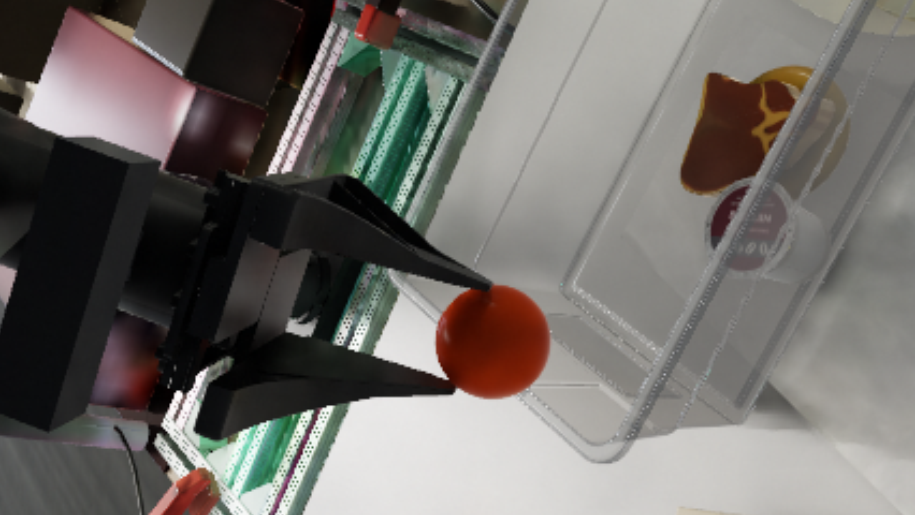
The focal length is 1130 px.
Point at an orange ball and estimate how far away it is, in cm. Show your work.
Position in the image: (486, 346)
Endpoints: (436, 355), (549, 329)
Apparent size = √((549 - 436)² + (355 - 329)²) = 116 px
True size ≈ 4.9 cm
Distance from the camera = focal length × true size / apparent size = 1130 × 4.9 / 116 = 47.7 cm
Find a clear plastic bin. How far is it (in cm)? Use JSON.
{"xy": [593, 157], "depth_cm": 65.3}
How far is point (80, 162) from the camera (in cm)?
34.7
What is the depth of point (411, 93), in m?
0.986
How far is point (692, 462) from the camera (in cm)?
58.6
